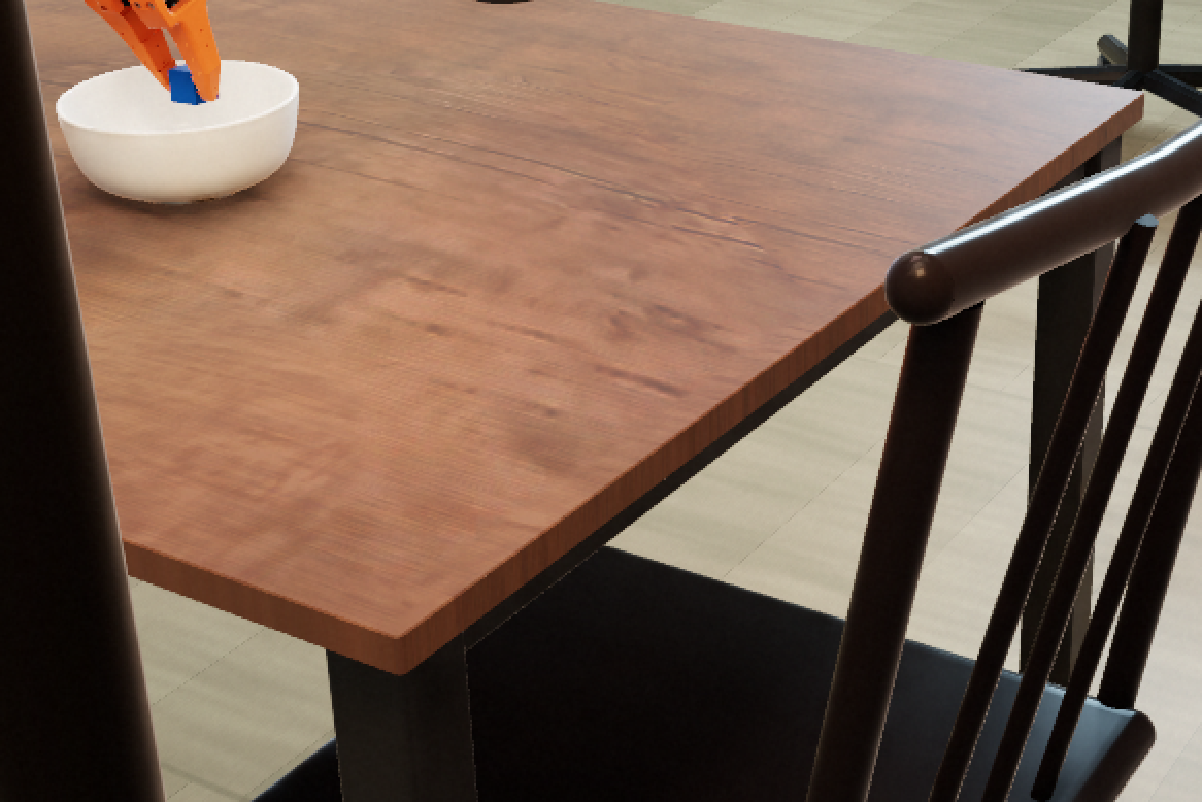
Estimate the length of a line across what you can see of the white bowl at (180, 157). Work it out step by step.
Actual size ≈ 12.5 cm
Edges: (66, 142), (296, 125)
Size in the image = √((296 − 66)² + (142 − 125)²) = 231 px
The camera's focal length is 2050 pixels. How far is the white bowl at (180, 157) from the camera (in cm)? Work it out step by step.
Distance = focal length × actual size / size in the image = 2050 × 12.5 / 231 = 110.9 cm
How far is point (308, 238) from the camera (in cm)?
112.5
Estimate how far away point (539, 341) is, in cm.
100.2
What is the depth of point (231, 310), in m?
1.037
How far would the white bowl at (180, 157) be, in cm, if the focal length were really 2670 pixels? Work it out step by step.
Distance = focal length × actual size / size in the image = 2670 × 12.5 / 231 = 144.5 cm
